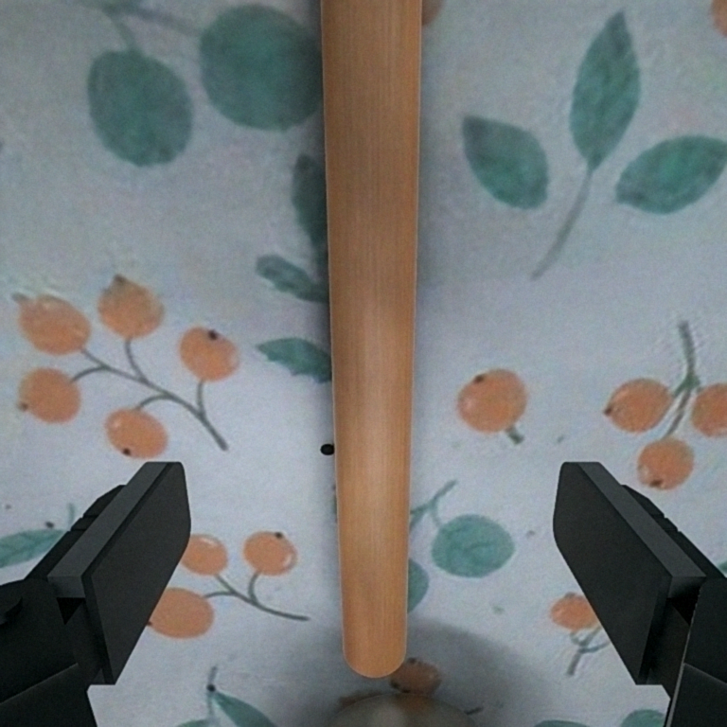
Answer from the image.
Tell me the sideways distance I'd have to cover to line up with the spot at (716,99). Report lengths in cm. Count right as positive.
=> +10.3
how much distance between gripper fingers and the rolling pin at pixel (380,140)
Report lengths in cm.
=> 8.6
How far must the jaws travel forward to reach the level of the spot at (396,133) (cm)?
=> 3.3
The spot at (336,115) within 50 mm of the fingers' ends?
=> No.
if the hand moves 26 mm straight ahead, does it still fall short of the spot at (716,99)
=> Yes.
